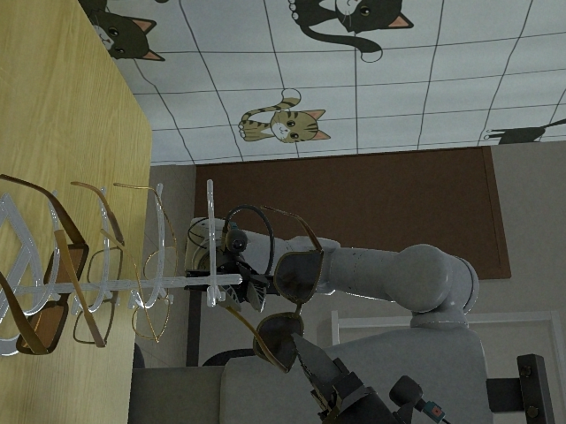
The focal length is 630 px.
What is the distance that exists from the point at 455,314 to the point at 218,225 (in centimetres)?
41.0

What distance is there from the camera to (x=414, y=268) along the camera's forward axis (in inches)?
41.10

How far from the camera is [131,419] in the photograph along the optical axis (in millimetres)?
1012

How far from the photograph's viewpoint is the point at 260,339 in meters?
0.58

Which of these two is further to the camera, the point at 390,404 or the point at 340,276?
the point at 340,276

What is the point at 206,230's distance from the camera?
0.99 metres

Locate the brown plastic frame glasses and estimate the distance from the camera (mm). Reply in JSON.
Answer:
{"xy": [46, 337], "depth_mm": 633}

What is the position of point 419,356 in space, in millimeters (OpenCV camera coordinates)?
(213, 226, 975)

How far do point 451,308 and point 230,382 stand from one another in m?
0.38

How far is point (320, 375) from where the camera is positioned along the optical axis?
2.096 ft

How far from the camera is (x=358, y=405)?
610 millimetres

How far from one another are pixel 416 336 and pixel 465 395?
11.4cm

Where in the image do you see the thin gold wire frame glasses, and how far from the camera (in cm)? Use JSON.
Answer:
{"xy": [143, 320], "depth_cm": 63.4}

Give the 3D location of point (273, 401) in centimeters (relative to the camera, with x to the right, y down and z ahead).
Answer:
(-1.5, 29.7, 98.1)

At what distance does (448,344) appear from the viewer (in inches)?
38.52

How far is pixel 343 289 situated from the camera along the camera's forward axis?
1205 mm

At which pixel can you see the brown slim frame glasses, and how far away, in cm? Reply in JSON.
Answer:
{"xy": [86, 326], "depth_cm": 63.8}

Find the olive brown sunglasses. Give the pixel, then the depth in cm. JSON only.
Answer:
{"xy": [276, 341], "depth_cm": 69.0}

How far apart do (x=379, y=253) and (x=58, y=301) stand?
64.3 cm

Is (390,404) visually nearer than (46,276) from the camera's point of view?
No

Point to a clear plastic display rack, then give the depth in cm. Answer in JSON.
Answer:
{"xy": [30, 251], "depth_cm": 70.4}

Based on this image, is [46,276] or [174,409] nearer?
[46,276]
